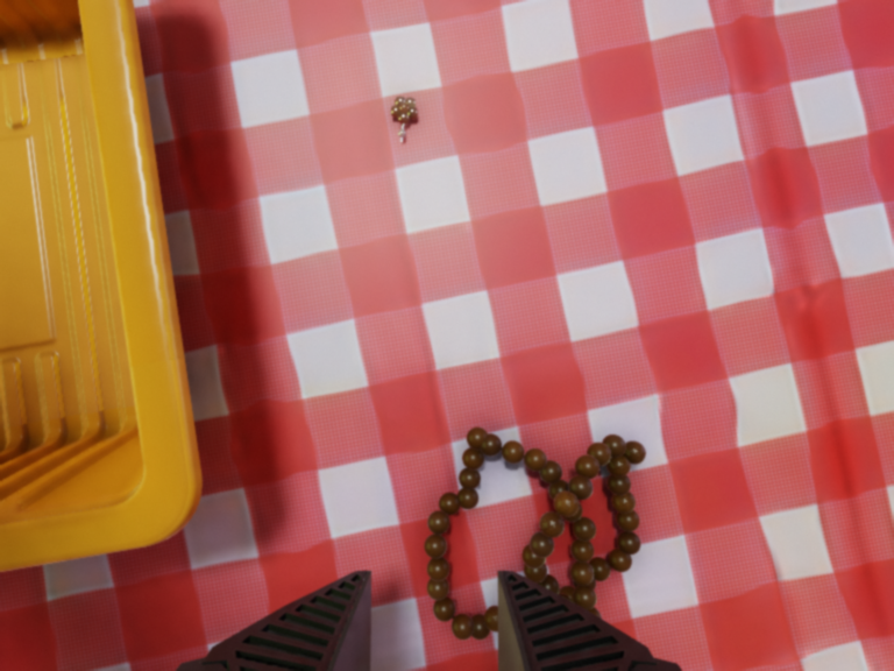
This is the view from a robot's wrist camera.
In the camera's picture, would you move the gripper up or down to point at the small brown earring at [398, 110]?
Up.

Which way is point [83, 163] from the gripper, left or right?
Left.

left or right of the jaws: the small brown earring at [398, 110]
Left.

